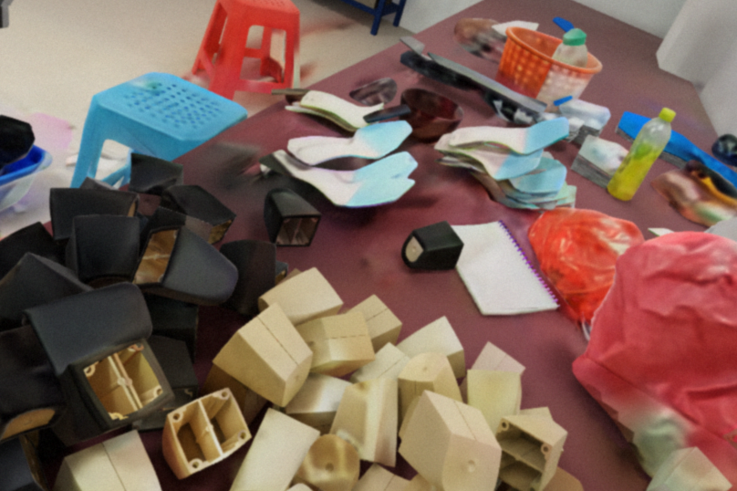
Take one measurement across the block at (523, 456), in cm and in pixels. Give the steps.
True size: about 7.0 cm
Edges: (514, 488), (536, 416)
Size in the image = sqrt((536 - 514)^2 + (488 - 416)^2) = 75 px
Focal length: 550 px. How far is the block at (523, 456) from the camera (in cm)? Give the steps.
Depth = focal length * true size / size in the image = 550 * 7.0 / 75 = 51.3 cm
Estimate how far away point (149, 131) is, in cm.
131.7
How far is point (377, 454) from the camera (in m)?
0.488
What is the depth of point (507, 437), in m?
0.524
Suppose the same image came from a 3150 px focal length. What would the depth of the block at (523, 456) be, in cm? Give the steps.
Depth = focal length * true size / size in the image = 3150 * 7.0 / 75 = 294.0 cm
